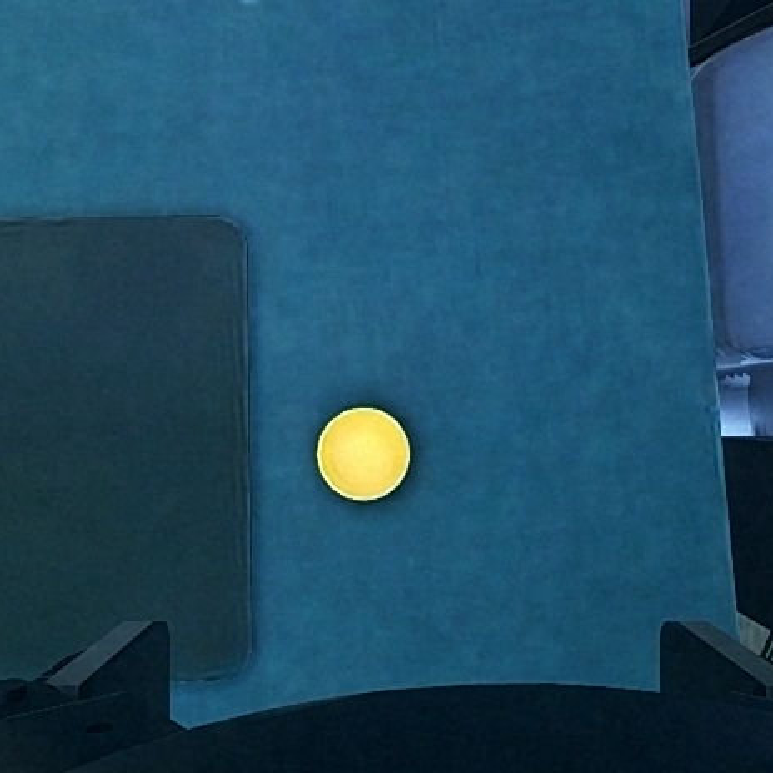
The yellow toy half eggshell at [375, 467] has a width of 47 millimetres.
